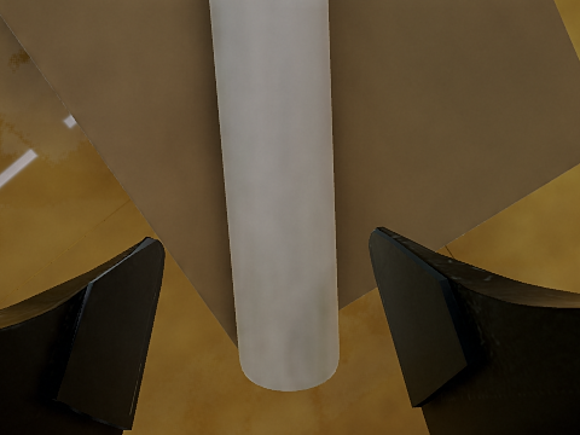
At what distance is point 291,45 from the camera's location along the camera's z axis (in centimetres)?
16.4

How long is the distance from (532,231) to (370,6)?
0.335m

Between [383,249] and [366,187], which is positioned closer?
[383,249]

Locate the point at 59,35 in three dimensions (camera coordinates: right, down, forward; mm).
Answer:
(-138, -109, 202)

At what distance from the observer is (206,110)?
0.721 ft

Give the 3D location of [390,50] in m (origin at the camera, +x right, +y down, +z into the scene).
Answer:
(0.063, -0.105, 0.228)

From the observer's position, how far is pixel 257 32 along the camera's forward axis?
161mm

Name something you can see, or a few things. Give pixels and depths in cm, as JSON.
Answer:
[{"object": "white roll", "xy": [293, 162], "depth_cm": 17.2}]

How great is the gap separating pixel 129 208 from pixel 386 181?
0.865 ft

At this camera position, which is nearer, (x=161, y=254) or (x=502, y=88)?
(x=161, y=254)

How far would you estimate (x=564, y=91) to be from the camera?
0.246 metres

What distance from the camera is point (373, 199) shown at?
24.3cm

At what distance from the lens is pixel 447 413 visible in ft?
0.324

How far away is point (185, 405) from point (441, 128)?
0.394m

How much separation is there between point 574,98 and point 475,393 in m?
0.249

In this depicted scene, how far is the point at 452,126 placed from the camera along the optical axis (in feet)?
0.791

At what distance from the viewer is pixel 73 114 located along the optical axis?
210 millimetres

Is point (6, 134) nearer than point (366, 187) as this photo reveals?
No
